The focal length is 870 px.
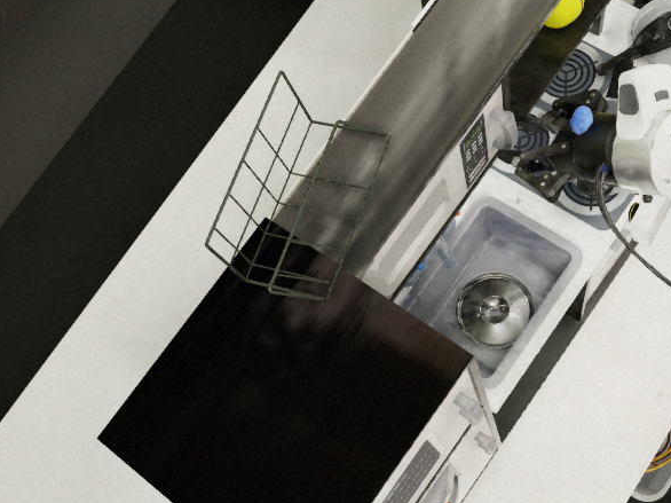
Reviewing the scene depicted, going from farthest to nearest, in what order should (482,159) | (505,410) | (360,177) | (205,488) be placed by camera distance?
(505,410), (482,159), (360,177), (205,488)

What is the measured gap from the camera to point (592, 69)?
135.1 cm

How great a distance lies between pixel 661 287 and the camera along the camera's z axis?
68.21 inches

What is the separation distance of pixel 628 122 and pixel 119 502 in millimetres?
940

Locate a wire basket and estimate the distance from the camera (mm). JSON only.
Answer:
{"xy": [362, 127], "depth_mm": 948}

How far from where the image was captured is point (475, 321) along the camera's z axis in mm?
1322

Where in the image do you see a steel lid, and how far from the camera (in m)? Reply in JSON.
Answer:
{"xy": [471, 301], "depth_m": 1.335}

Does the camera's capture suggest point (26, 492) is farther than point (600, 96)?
Yes

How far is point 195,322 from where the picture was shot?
95.4 centimetres

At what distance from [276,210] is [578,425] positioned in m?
0.970

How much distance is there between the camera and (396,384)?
0.883 meters

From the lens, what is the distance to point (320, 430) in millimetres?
885

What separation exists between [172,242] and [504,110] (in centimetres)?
65.3

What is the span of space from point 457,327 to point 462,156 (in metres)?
0.398

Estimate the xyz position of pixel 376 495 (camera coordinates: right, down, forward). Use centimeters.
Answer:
(4.0, 24.2, 85.2)

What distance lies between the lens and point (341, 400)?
89.0 centimetres

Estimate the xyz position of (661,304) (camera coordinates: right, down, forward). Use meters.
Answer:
(0.656, 0.106, 1.722)

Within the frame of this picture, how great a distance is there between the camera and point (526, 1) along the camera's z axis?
3.260 ft

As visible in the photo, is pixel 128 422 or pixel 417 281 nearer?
pixel 128 422
